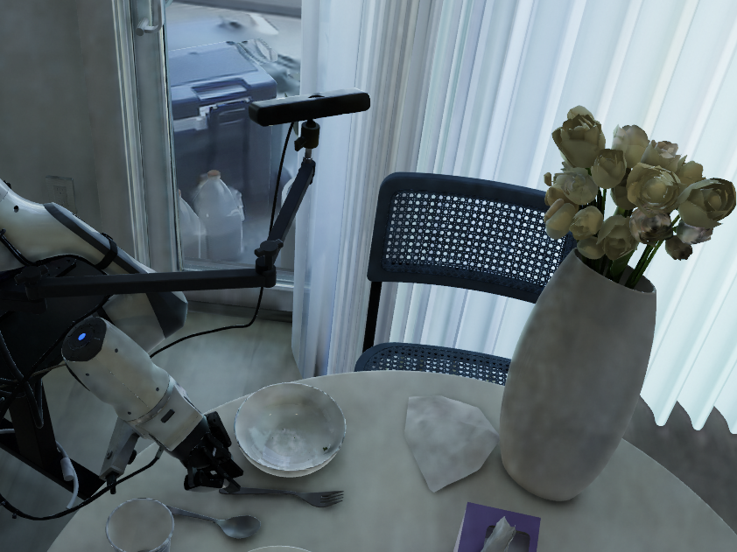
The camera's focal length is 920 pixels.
Q: Tell me the distance between point [444, 69] and the vase located at [555, 414]. Give it in m. Answer in JSON.
A: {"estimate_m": 0.89}
Q: Which sits further from the lens, the cream flowers located at [675, 178] or the chair located at [525, 199]? Answer in JSON.
A: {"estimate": "chair"}
Q: Estimate the distance from the camera to the white bowl located at [305, 421]. Give it in m. Answer in JSON.
A: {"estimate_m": 1.52}
Q: Which is at less depth: the vase located at [555, 414] or point [33, 510]? Answer in JSON.
A: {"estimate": "vase located at [555, 414]"}
Q: Which is farther away in this picture, point [69, 202] or point [476, 68]? Answer in JSON.
A: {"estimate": "point [69, 202]"}
